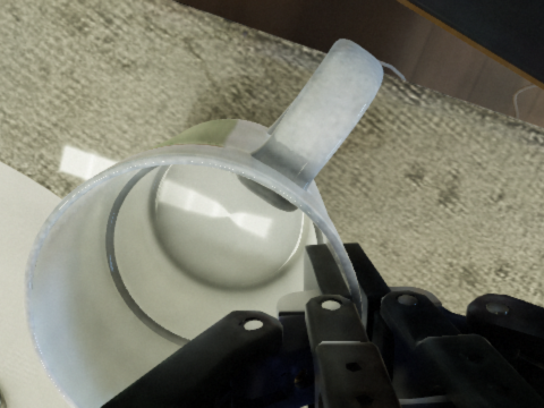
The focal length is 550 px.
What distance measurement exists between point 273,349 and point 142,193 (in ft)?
0.384

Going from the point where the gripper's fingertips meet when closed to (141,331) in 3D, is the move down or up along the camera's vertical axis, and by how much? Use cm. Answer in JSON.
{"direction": "down", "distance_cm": 2.4}

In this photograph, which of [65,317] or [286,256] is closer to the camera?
[65,317]

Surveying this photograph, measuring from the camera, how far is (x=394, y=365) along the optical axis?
0.123m

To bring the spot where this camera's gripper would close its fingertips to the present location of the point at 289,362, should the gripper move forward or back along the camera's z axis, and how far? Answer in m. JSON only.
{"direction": "back", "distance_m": 0.055}

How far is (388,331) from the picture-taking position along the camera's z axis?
12.8cm

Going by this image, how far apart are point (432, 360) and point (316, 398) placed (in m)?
0.023

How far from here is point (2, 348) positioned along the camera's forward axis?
46.8 centimetres

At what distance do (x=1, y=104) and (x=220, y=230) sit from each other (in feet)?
0.422

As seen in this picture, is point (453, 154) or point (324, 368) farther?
point (453, 154)

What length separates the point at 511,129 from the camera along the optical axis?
0.262m

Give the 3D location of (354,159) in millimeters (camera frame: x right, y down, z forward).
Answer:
(40, -22, 267)

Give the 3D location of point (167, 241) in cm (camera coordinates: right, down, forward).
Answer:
(-4.5, 1.6, 23.4)

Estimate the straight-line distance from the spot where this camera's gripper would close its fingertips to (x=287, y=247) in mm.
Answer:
60

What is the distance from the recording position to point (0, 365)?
0.476 metres

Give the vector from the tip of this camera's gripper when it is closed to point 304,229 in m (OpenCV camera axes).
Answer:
(-0.005, -0.011, 0.056)

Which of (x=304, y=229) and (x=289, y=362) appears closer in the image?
(x=289, y=362)

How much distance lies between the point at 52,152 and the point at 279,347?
0.639 feet

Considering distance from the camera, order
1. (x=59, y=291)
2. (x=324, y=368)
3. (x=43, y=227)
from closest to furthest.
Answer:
(x=324, y=368)
(x=43, y=227)
(x=59, y=291)

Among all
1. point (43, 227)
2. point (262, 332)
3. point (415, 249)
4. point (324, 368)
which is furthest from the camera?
point (415, 249)

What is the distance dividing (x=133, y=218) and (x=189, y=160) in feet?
0.293

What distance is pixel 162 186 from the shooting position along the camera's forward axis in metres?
0.227

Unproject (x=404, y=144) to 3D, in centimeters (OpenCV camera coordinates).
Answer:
(6.3, -2.8, 26.5)

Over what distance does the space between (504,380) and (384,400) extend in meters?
0.022

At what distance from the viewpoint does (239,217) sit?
229mm

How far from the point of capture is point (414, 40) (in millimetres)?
1101

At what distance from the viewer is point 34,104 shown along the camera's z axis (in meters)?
0.262
